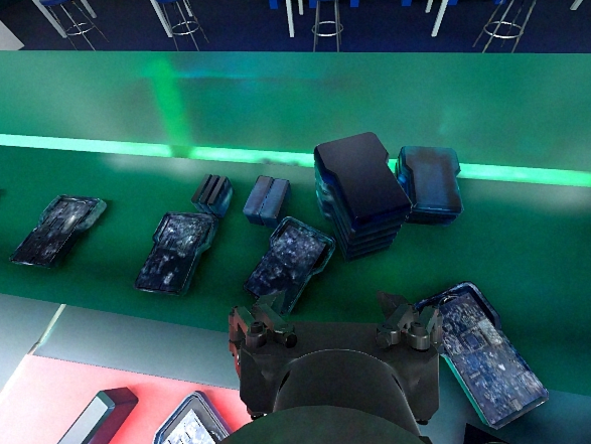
Not the pixel distance, the real one: how far is the dark circuit board seen at x=288, y=264 from the shell seen at x=375, y=181? Use a full sentence.

The Euclidean distance from the dark circuit board seen at x=288, y=264 to the shell seen at x=375, y=181 measures 188 millimetres.

Does pixel x=347, y=76 appear closer to the camera than pixel x=550, y=176 in this picture? (Y/N)

N

The battery pack seen at x=260, y=196 is how far from the camera? Use a full sentence.

The range from the camera to the battery pack seen at x=260, y=196 is 425 millimetres.

What's the distance from my viewpoint to the dark circuit board seen at x=288, y=264? Use a full sentence.

The scene depth at the dark circuit board seen at x=288, y=264 is 386 millimetres.

How far does pixel x=311, y=383 lie from the point of view of this shot? Use a full sentence.

The camera is separated from pixel x=311, y=383 by 76 millimetres.

